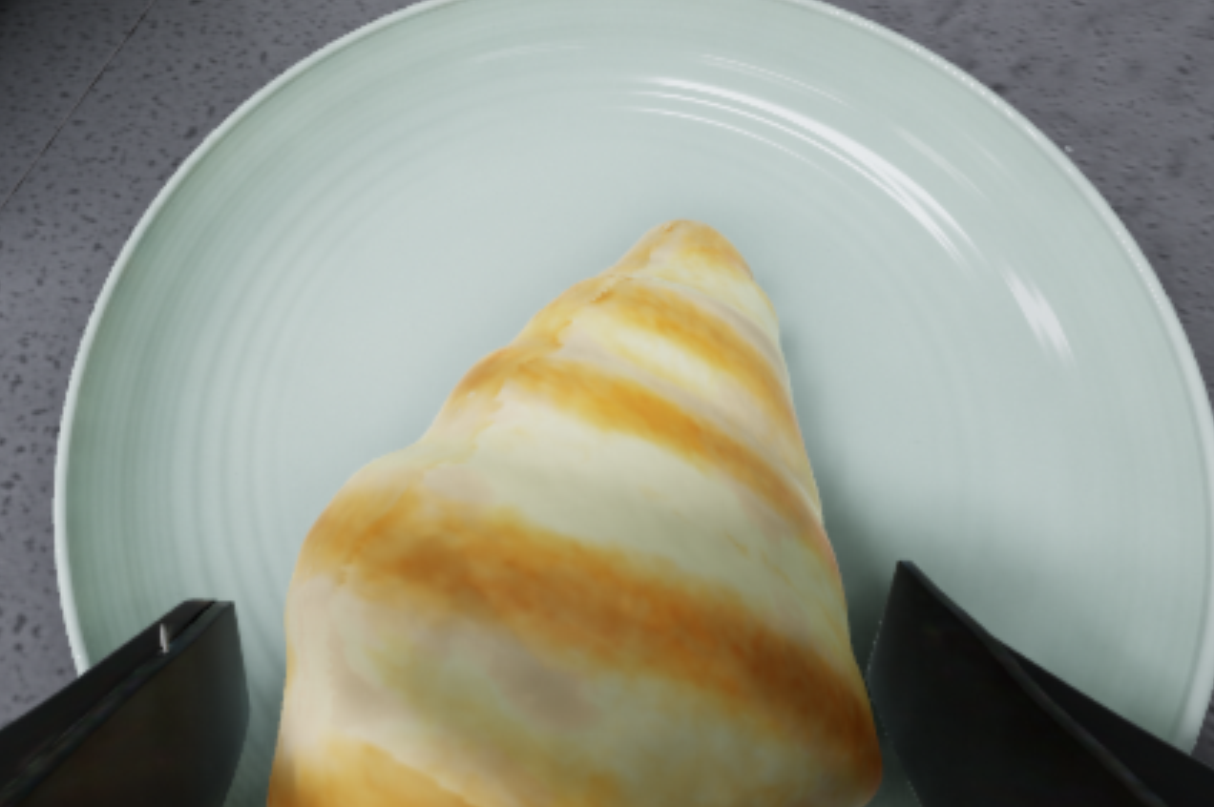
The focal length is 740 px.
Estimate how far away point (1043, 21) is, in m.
0.186
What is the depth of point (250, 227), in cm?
16.3
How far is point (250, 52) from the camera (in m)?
0.204
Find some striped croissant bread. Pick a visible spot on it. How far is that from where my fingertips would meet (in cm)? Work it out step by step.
Where the fingertips would meet: pixel (554, 636), depth ≈ 11.3 cm
Striped croissant bread: pixel (631, 779), depth ≈ 7.5 cm
Ahead = object depth − fingertip depth = 7.5 − 11.3 = -3.8 cm
Right of the fingertips ≈ 0.5 cm
Down from the fingertips ≈ 0.1 cm
Straight-line distance = √(ahead² + right² + down²) = √((-3.8)² + 0.5² + 0.1²) = 3.8 cm
